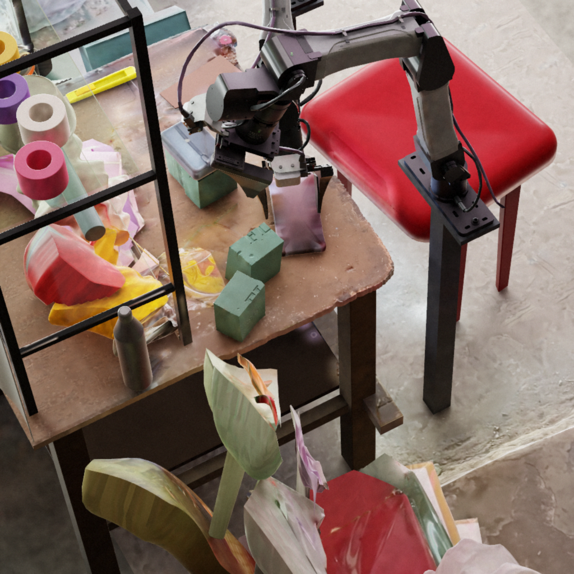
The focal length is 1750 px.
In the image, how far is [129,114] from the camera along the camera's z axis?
126.34 inches

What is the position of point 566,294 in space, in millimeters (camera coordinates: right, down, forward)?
(607, 15, 3810)

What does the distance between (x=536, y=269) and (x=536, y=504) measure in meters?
0.66

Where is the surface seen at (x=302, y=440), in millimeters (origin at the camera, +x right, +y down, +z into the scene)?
(24, 245, 2785)

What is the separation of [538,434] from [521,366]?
183mm

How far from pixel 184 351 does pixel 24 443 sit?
0.86m

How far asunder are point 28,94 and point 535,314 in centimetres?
154.1

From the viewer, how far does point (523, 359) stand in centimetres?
371.8

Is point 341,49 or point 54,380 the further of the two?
point 54,380

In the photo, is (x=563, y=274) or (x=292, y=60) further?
(x=563, y=274)

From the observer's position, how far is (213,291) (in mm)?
2972

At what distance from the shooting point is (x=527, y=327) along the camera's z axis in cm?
376.5

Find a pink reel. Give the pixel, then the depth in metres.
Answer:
[43,178], 2.474 metres

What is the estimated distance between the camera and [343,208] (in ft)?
10.05

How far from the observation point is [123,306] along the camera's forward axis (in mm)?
2715

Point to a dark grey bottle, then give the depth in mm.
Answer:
[126, 329], 2725 mm

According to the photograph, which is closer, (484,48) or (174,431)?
(174,431)

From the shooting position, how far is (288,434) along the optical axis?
10.963 ft

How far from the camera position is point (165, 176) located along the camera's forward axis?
2.55 m
